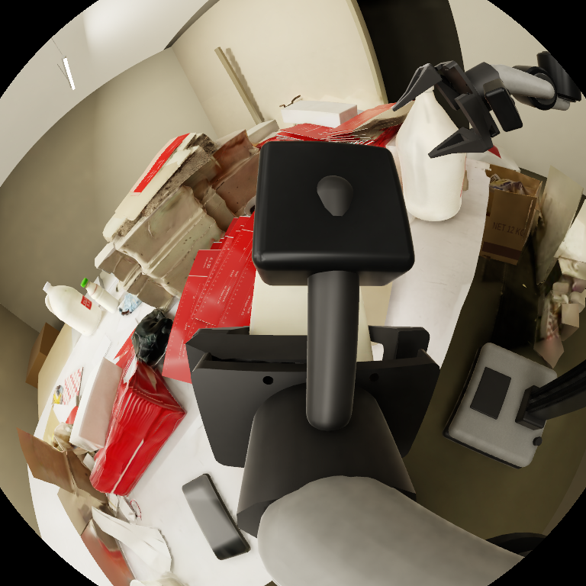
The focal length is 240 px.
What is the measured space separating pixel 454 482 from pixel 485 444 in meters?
0.273

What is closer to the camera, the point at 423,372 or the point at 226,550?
the point at 423,372

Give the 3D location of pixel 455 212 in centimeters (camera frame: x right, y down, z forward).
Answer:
(36.2, -18.0, 43.7)

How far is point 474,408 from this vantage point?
2.390 feet

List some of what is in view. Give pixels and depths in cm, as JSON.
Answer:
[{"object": "black plastic bag", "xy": [157, 333], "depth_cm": 53.9}, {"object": "white block", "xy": [98, 423], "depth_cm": 39.3}, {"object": "crumpled white paper", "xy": [155, 530], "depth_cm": 27.3}]

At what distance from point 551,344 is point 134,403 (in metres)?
1.745

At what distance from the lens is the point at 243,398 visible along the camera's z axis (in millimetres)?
88

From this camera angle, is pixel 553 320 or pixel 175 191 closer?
pixel 175 191

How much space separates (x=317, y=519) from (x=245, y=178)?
819 mm

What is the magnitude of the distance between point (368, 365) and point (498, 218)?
1527 millimetres

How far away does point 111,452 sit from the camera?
32.1cm

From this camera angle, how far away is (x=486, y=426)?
0.663 meters

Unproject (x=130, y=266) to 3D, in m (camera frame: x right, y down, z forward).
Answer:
(-0.442, -0.071, 0.553)

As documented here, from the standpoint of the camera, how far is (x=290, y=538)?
0.030 metres

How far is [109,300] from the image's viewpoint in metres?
0.778

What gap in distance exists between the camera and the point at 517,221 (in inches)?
35.82

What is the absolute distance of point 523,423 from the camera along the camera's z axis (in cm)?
55.6

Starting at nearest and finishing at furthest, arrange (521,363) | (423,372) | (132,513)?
(423,372) < (132,513) < (521,363)
